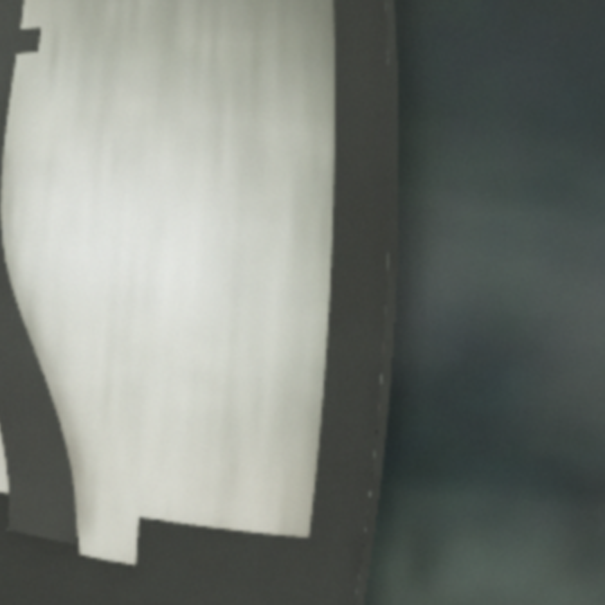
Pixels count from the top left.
1. What is the depth value of the surface at (133, 57)?
142 millimeters
2. Guess how far the flat rectangular panel @ (86, 167) is from the lens.
142 millimeters
3. I need to know if the surface at (169, 28) is closer than 90 millimeters to the camera. Reply YES or NO.
NO
4. Report the depth value at the surface at (194, 495).
140 millimeters
